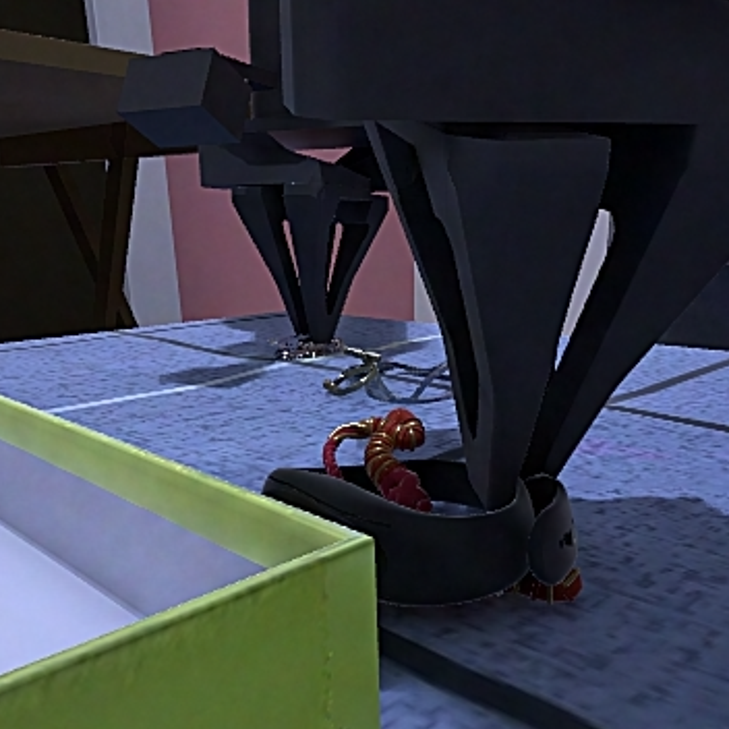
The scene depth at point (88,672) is 0.06m.
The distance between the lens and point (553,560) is 0.13m.
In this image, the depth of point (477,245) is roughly 0.11m.
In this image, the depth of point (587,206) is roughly 0.11m.
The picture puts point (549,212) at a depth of 0.11m.
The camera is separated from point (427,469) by 0.18m.
